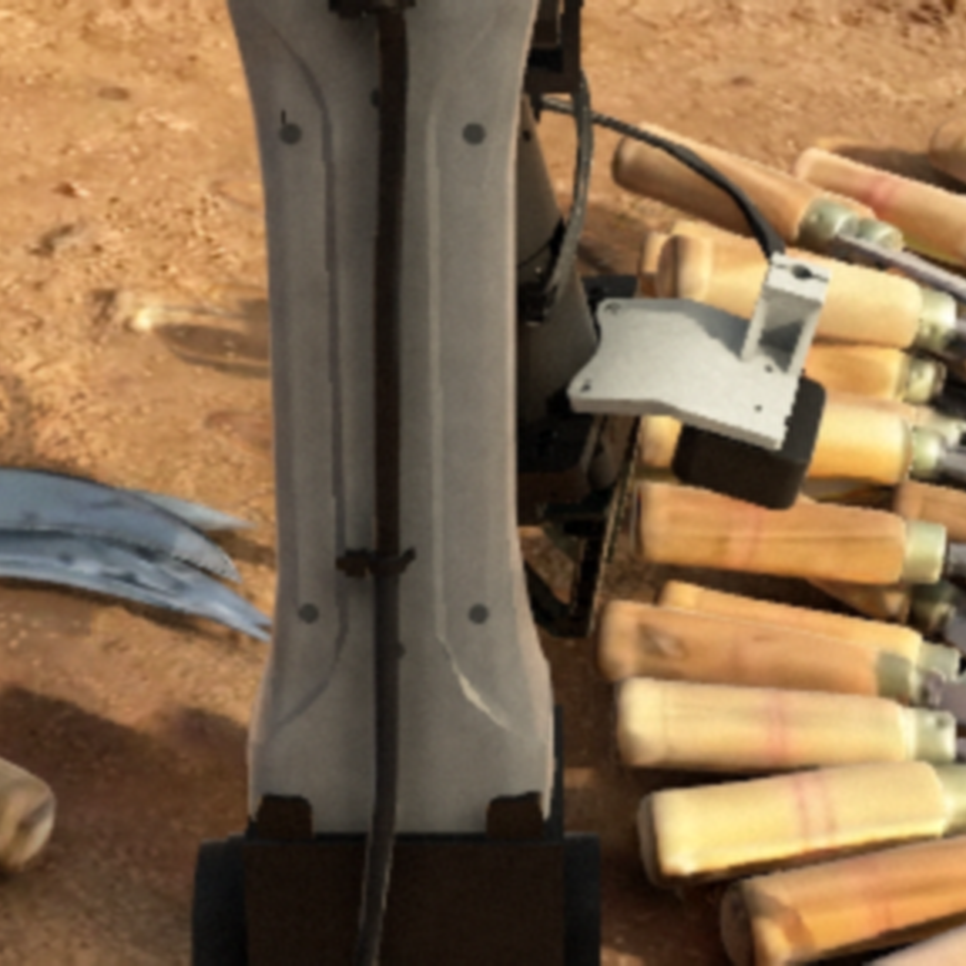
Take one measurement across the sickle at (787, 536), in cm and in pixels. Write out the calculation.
Real span ≈ 11.3 cm
Opposite edges: (630, 520), (945, 552)
Span in pixels = √((945 − 630)² + (552 − 520)²) = 317 px
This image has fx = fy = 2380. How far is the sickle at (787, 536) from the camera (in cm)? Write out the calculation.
Depth = focal length × real span ÷ span in pixels = 2380 × 11.3 ÷ 317 = 84.8 cm
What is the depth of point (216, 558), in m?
0.916
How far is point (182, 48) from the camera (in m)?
1.352
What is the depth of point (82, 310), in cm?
109.0
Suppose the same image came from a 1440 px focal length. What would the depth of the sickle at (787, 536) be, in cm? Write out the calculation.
Depth = focal length × real span ÷ span in pixels = 1440 × 11.3 ÷ 317 = 51.3 cm
